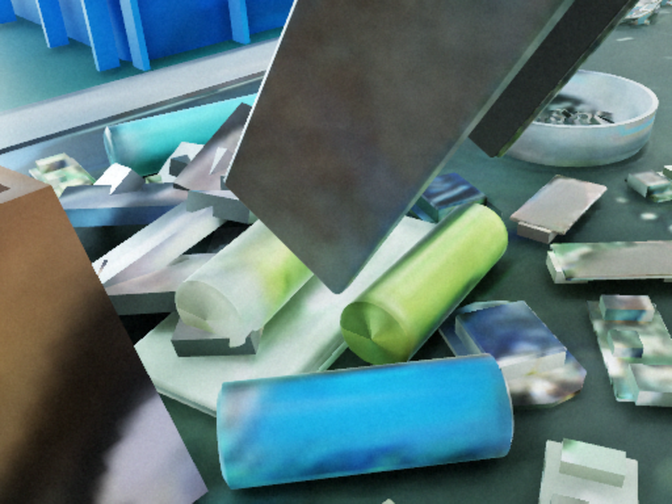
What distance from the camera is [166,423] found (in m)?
0.108

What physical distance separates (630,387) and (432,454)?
0.046 metres

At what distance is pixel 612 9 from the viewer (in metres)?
0.133

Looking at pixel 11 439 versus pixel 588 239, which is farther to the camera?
pixel 588 239

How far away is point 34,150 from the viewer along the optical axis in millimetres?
250

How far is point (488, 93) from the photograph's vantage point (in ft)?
0.273

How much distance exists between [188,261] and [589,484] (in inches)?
3.71

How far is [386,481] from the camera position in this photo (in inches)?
4.67

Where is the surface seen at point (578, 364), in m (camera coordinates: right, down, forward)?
(0.049, 0.023, 0.138)

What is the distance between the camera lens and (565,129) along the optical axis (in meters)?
0.209

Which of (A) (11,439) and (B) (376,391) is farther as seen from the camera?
(B) (376,391)

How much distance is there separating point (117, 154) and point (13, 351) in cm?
13.6

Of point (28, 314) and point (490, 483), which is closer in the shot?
point (28, 314)

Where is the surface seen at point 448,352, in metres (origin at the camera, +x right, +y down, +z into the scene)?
(0.024, 0.021, 0.146)

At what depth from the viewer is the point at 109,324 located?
3.78 inches

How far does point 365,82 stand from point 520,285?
0.288 feet

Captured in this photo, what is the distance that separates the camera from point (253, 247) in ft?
0.474
